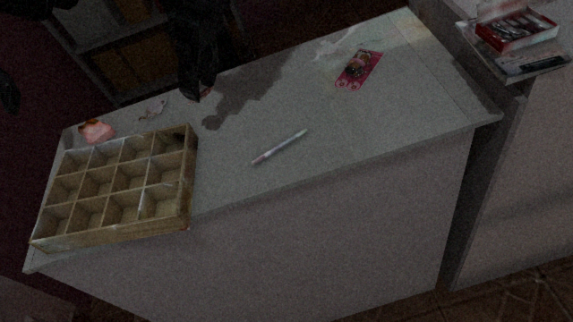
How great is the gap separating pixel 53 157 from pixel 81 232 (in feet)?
4.686

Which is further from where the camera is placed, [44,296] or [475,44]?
[44,296]

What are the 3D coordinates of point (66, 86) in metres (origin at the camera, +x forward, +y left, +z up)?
(2.116, 1.296, 0.441)

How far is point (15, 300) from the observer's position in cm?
134.1

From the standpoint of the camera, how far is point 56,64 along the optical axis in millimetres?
2092

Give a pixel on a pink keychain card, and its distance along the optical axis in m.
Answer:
(356,74), 0.744 m

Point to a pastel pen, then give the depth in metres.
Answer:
(277, 148), 0.686 metres

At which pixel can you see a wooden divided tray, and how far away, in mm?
(143, 197), 645 mm

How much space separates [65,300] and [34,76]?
1146mm

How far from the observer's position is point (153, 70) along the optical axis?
96.69 inches

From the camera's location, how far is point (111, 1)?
7.099 feet

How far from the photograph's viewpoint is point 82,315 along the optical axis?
164.1 centimetres

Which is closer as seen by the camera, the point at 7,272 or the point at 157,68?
the point at 7,272

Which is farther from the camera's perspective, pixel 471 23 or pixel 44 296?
pixel 44 296

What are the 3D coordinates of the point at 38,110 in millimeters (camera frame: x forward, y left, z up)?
(1812, 1250, 255)

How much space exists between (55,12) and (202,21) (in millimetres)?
1986

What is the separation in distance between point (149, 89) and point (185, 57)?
2.076 m

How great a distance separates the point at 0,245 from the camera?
1.355m

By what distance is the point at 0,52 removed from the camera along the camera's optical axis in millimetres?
1687

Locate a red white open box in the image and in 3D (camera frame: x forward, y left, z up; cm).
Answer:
(488, 12), at (56.4, -31.7, 23.4)

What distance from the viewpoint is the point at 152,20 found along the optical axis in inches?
84.33
